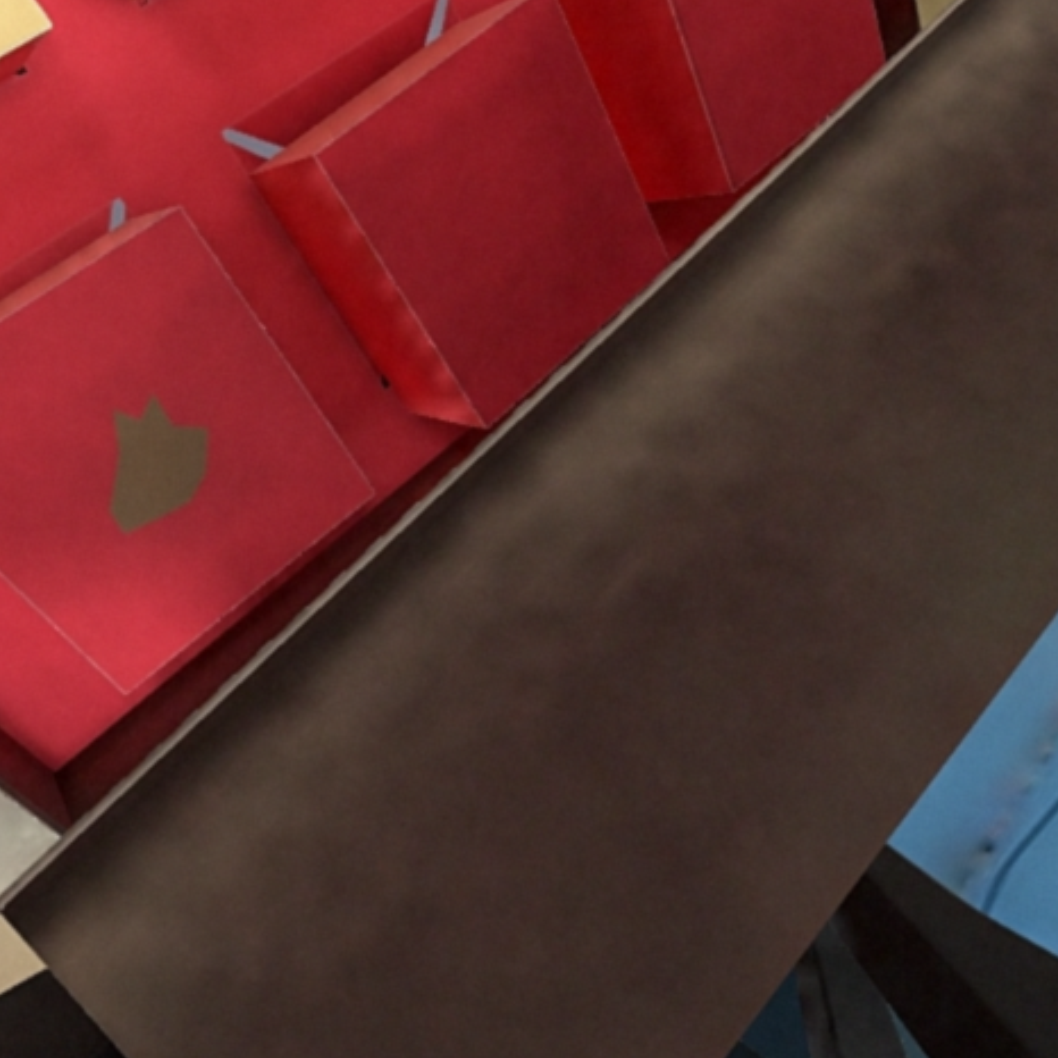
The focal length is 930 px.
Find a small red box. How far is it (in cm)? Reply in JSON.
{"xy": [536, 216], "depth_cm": 25.2}
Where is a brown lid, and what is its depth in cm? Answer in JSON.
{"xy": [384, 859], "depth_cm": 4.5}
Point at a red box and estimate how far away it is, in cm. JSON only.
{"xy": [171, 421], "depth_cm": 21.4}
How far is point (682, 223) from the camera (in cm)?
34.2
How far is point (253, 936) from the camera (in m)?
0.043
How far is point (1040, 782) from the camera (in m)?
0.407
